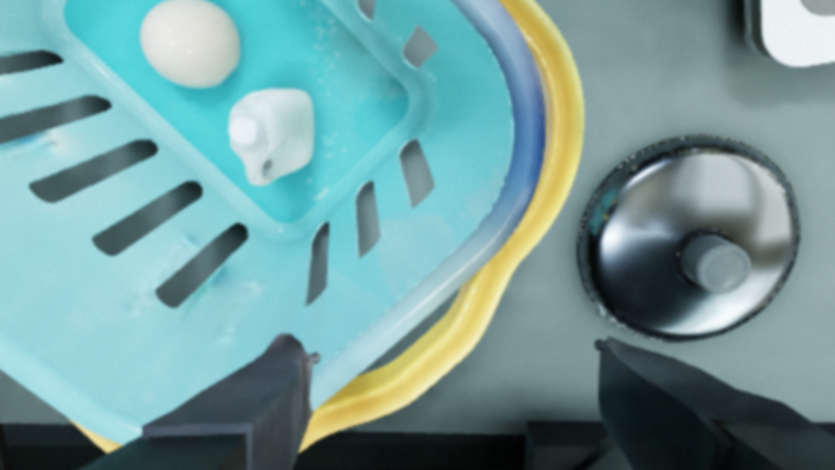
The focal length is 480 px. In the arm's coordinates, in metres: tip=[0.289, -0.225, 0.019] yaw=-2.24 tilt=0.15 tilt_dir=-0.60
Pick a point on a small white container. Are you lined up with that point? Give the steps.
Small white container: at (266, 132)
Spot straight below the gripper: (436, 233)
Gap right in the image ≈ -0.067 m
Gap up in the image ≈ 0.027 m
Image right, in the arm's axes = (cos(yaw), sin(yaw)) = (cos(-2.24), sin(-2.24)) = (-0.620, -0.784)
Image up, in the arm's axes = (-sin(yaw), cos(yaw)) = (0.784, -0.620)
Move = gap right × image right + gap up × image up = -0.067 × (-0.620, -0.784) + 0.027 × (0.784, -0.620) = (0.063, 0.036) m
New position = tip + move = (0.289, -0.225) + (0.063, 0.036) = (0.352, -0.189) m
Length of the move = √(0.063² + 0.036²) = 0.073 m
Lined up (within 0.02 m)? 0.073 ≥ 0.02, so no
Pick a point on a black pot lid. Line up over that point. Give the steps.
Black pot lid: at (702, 211)
Spot straight below the gripper: (436, 233)
Gap right in the image ≈ 0.140 m
Gap up in the image ≈ -0.021 m (as if seen from straight overhead; perspective puts the point's pixel above the landing spot)
Image right, in the arm's axes = (cos(yaw), sin(yaw)) = (cos(-2.24), sin(-2.24)) = (-0.620, -0.784)
Image up, in the arm's axes = (-sin(yaw), cos(yaw)) = (0.784, -0.620)
Move = gap right × image right + gap up × image up = 0.140 × (-0.620, -0.784) + (-0.021) × (0.784, -0.620) = (-0.103, -0.097) m
New position = tip + move = (0.289, -0.225) + (-0.103, -0.097) = (0.186, -0.322) m
Length of the move = √((-0.103)² + (-0.097)²) = 0.141 m
Lined up before the move (within 0.02 m)? 0.141 ≥ 0.02, so no
